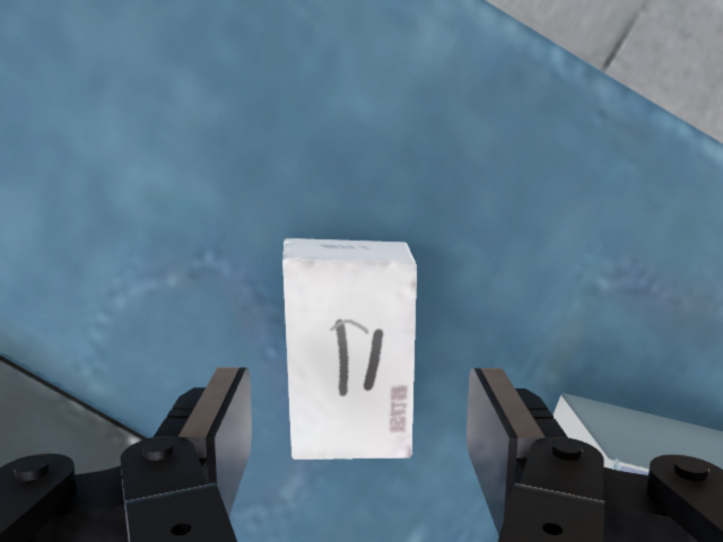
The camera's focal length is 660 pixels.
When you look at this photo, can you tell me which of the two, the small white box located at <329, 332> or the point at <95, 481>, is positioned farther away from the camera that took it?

small white box located at <329, 332>

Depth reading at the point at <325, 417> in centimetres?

18.7

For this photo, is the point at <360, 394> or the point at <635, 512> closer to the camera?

point at <635, 512>

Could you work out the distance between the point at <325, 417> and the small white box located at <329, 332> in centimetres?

2.5

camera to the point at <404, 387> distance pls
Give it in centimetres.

18.5

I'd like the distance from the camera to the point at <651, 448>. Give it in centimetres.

19.2

